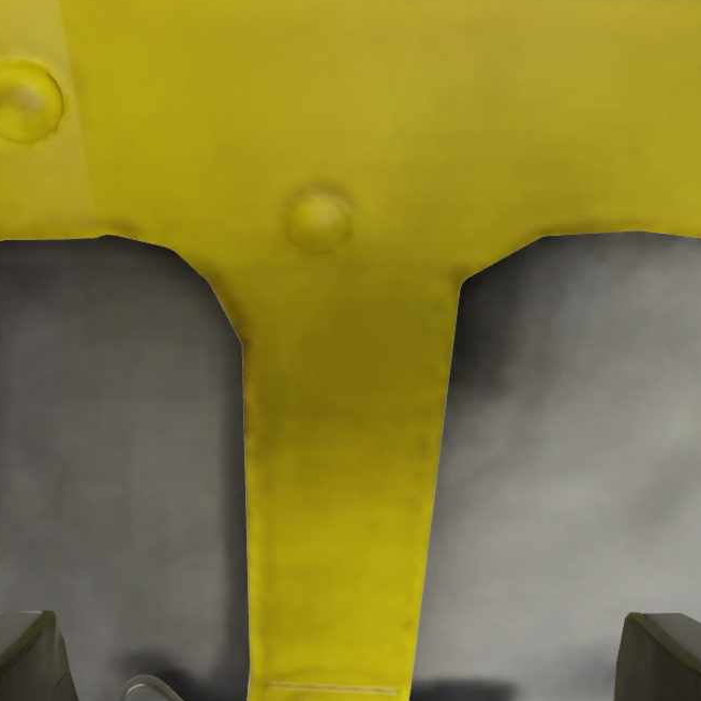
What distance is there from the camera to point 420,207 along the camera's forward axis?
0.348 feet

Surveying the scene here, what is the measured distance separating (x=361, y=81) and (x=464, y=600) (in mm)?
77

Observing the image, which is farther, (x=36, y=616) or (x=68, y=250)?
(x=68, y=250)

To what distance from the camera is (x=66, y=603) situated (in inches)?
6.11

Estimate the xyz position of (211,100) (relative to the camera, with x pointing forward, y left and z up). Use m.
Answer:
(0.100, 0.011, 0.019)

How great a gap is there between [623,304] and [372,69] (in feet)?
0.137

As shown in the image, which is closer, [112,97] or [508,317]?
[112,97]

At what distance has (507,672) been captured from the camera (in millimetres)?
165

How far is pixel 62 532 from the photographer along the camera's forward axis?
5.79 inches

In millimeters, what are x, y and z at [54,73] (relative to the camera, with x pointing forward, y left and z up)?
(98, 23, 21)

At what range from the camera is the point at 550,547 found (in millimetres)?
150

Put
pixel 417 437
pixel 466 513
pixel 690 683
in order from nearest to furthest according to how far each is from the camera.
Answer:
pixel 690 683, pixel 417 437, pixel 466 513

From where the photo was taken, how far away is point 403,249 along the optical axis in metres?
0.109

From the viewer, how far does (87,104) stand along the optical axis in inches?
3.92

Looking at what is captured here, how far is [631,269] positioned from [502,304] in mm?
13

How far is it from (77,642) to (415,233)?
80 millimetres

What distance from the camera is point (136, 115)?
100 mm

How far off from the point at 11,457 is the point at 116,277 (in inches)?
1.11

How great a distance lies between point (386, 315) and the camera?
11.3 cm

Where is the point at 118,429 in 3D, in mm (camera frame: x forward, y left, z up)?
(137, 25, -8)

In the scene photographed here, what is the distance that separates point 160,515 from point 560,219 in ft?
0.204

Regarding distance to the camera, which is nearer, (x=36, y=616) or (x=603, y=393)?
(x=36, y=616)

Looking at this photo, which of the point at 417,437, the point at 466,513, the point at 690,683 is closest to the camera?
the point at 690,683
